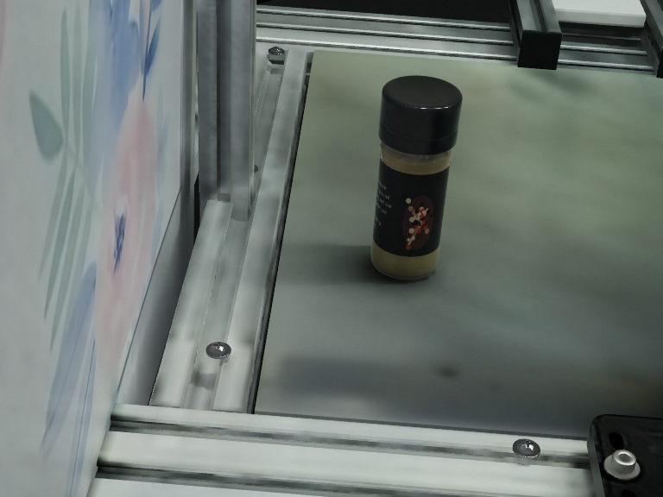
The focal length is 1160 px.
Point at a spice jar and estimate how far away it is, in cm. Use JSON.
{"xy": [400, 229], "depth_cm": 61.5}
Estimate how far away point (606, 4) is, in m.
0.932
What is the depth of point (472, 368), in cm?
57.3
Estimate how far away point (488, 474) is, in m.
0.513
